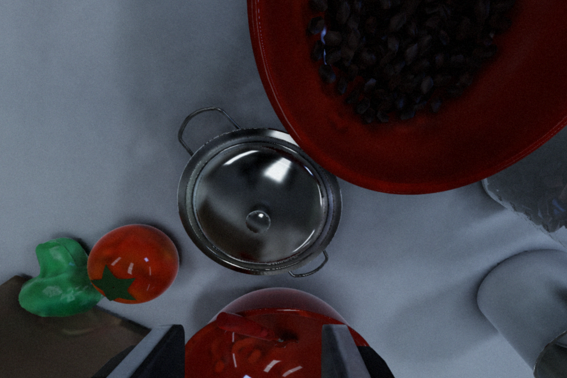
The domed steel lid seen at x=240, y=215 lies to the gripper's left.
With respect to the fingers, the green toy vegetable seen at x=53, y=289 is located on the left.
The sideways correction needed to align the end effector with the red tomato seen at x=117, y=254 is 106 mm left.
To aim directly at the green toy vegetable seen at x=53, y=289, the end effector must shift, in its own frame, down.
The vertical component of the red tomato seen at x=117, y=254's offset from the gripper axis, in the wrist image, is 3 mm up.
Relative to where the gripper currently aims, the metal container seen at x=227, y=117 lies 23 mm left and 88 mm up.
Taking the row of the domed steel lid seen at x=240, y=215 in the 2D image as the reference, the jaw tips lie below it.
